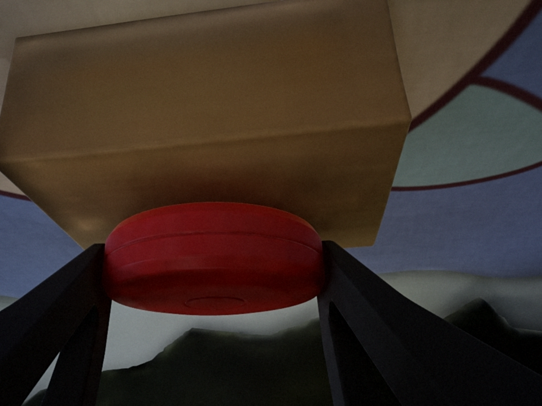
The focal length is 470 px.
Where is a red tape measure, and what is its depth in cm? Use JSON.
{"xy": [157, 262], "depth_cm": 8.9}
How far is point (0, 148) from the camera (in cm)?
9.8
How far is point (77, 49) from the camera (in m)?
0.107
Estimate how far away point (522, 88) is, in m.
0.133
